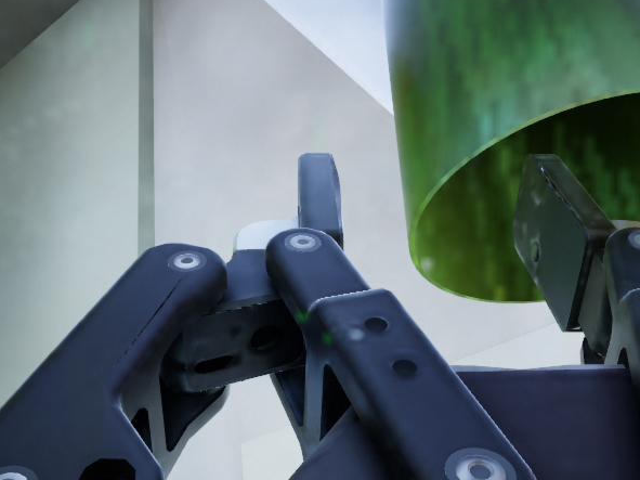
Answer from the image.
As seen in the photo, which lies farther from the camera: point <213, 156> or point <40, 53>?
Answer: Point <40, 53>.
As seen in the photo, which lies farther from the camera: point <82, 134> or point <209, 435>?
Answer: Point <82, 134>.
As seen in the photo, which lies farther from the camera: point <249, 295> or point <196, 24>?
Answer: Point <196, 24>.
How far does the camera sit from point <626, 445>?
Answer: Around 3.6 inches.
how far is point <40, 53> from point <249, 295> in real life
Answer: Around 53.5 inches.
